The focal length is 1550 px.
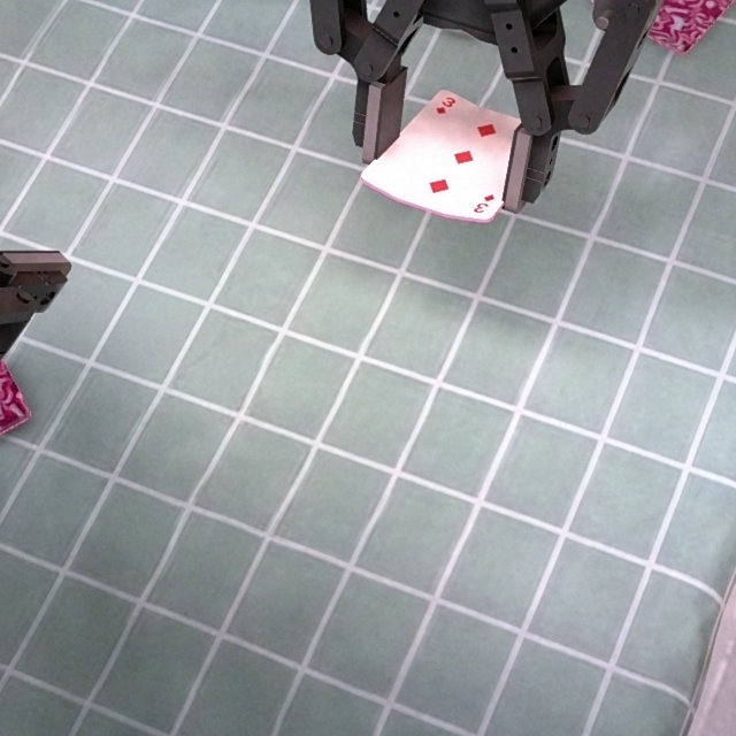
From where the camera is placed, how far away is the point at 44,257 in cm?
55.6

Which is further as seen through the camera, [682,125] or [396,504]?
[682,125]

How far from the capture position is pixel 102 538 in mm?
667

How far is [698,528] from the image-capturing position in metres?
0.644

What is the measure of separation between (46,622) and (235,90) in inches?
11.17

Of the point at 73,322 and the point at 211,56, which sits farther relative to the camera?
the point at 211,56

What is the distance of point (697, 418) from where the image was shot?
66.8 centimetres

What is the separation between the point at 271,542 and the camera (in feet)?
2.158

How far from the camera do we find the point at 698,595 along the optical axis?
0.633 meters

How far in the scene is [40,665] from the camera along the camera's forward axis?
2.107 feet

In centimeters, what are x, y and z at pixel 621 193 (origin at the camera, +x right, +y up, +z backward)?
(11.8, 8.1, -72.3)

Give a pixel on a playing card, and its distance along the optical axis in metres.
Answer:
(443, 147), 0.639 metres

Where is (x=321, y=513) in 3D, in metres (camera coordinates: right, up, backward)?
(-0.020, -0.062, -0.662)

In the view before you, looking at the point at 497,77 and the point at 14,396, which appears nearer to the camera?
the point at 14,396

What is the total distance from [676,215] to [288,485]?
0.719ft

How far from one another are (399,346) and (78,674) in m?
0.200

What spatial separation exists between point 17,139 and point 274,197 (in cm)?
13.6

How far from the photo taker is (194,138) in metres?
0.763
